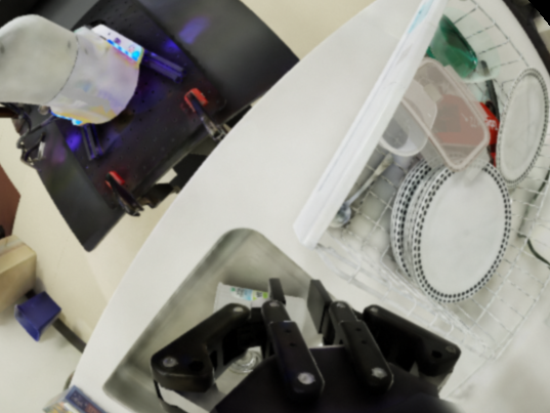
Question: what's the forward distance to the white wire dish rack at <373, 124> from the fingertips along the approach axis
Answer in a sentence.
Answer: Only counting the approach direction, the white wire dish rack at <373, 124> is forward of the fingertip plane by 9.0 centimetres.

Question: what's the forward distance to the clear plastic food container at <438, 90> from the fingertips along the approach axis
Answer in a sentence.
Answer: Only counting the approach direction, the clear plastic food container at <438, 90> is forward of the fingertip plane by 14.9 centimetres.

Question: what's the forward distance to the point at <108, 147> from the fingertips along the approach axis
Answer in a sentence.
Answer: Only counting the approach direction, the point at <108, 147> is forward of the fingertip plane by 27.6 centimetres.

Question: what's the forward distance to the steel spoon at <342, 215> from the fingertips along the approach axis
Answer in a sentence.
Answer: Only counting the approach direction, the steel spoon at <342, 215> is forward of the fingertip plane by 21.7 centimetres.

Question: what's the forward distance to the point at <336, 99> from the fingertips along the approach axis
Answer in a sentence.
Answer: Only counting the approach direction, the point at <336, 99> is forward of the fingertip plane by 22.0 centimetres.

